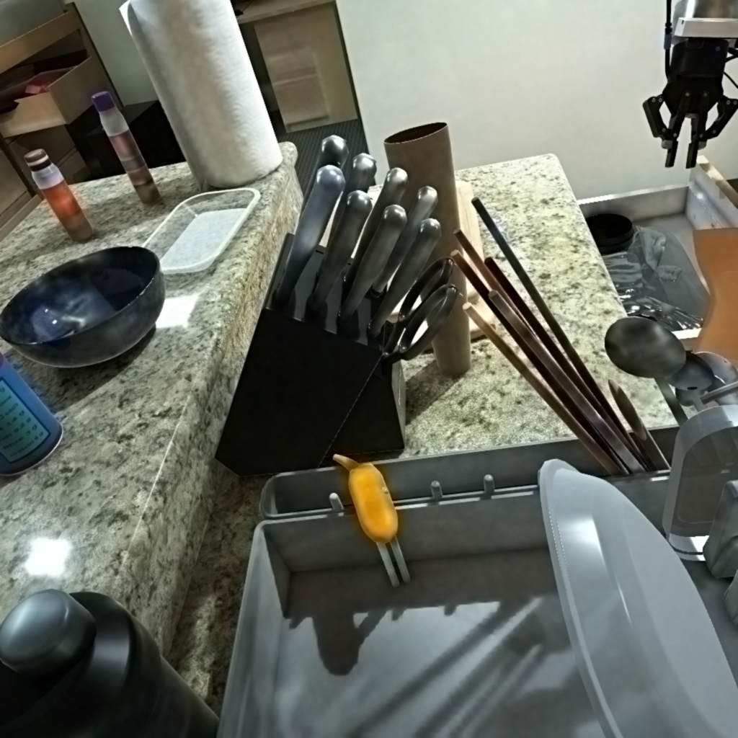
How far would I have to move to get from the orange peeler near (377, 504) to the chopstick near (584, 375) in a straight line, in millimetres? 182
Which one's further back, the dark bowl near (83, 289) or the kitchen scissors near (450, 290)? dark bowl
I want to know how far the clear plastic container near (194, 241) is from the camera. Use millimetres. 848
Tell me the distance from the viewpoint to the paper towel roll near (214, 102). Use millimetres. 877
The spot at pixel (314, 473) is how far from the camera, in millimetres? 510
